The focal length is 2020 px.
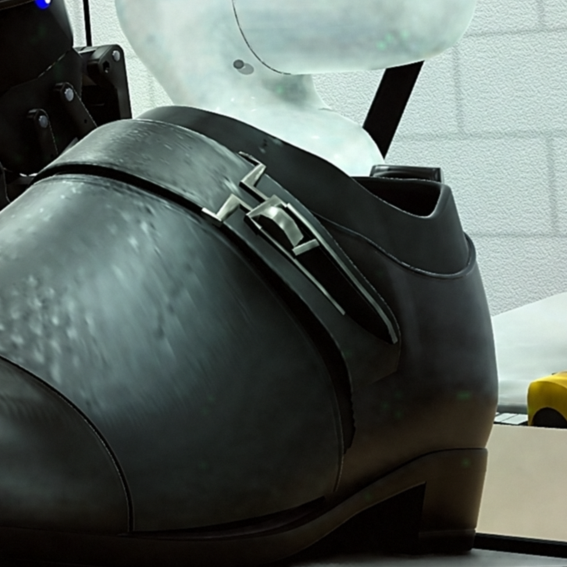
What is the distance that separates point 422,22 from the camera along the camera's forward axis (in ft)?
3.904

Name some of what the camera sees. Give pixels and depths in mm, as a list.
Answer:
- black shoe (176, 397): 403 mm

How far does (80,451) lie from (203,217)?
8.3cm

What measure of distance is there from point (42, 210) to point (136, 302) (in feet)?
0.124

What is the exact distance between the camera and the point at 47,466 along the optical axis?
1.214 ft

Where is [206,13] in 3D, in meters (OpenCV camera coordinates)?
(-0.048, -0.168, 1.258)

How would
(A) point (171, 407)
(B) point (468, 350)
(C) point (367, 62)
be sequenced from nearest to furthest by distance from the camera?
1. (A) point (171, 407)
2. (B) point (468, 350)
3. (C) point (367, 62)

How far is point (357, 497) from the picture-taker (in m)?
0.456

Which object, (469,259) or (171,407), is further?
(469,259)

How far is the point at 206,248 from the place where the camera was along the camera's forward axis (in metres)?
0.437

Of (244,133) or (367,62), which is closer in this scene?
(244,133)

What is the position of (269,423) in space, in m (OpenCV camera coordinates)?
(-0.003, 0.029, 0.421)

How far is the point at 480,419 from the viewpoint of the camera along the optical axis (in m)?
0.516

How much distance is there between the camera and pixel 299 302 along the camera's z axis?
44.5 centimetres

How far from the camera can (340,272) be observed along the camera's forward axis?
45.5 centimetres

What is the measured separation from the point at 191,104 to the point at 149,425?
0.898m

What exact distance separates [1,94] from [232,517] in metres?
0.587

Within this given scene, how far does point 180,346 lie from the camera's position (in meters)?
0.413
